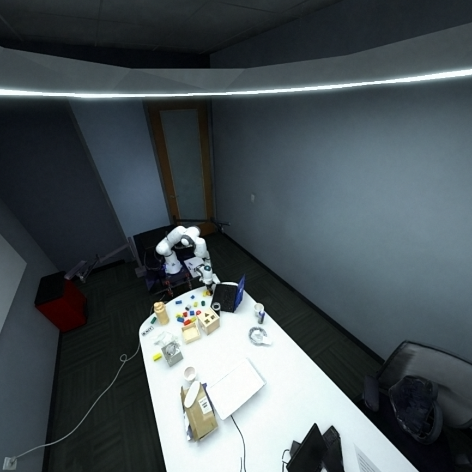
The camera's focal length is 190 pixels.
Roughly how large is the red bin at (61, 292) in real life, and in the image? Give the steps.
True span ≈ 77.7 cm
Opposite edges: (41, 278), (79, 326)
Span in the image = √((79 − 41)² + (326 − 278)²) = 61 px
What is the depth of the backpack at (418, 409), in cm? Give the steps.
True span ≈ 29.9 cm
Opposite edges: (394, 413), (440, 406)
Span in the image = √((440 − 394)² + (413 − 406)²) = 47 px
Distance from the camera = focal length × true span / span in the image = 190 × 29.9 / 47 = 120.9 cm
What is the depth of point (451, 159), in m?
1.13
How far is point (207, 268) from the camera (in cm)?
172.4
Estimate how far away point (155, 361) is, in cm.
145.0
